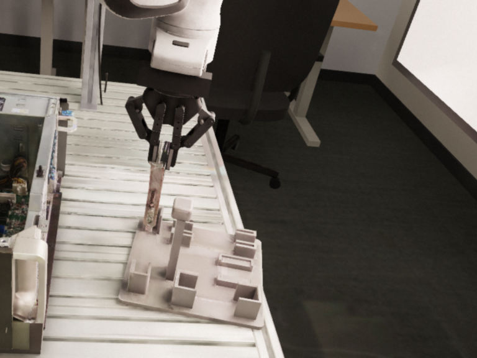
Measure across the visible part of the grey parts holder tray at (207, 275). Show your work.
Physical span ≈ 22.0 cm
Edges: (131, 247), (262, 272)
Span in pixels = √((262 − 131)² + (272 − 247)²) = 133 px
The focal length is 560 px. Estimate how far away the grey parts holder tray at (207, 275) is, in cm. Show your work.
Distance from the camera = focal length × physical span ÷ span in pixels = 560 × 22.0 ÷ 133 = 92.6 cm
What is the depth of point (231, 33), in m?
2.061
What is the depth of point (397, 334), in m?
2.022
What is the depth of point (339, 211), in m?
2.644
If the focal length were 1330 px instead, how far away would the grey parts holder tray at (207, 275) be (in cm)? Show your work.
Distance from the camera = focal length × physical span ÷ span in pixels = 1330 × 22.0 ÷ 133 = 220.0 cm
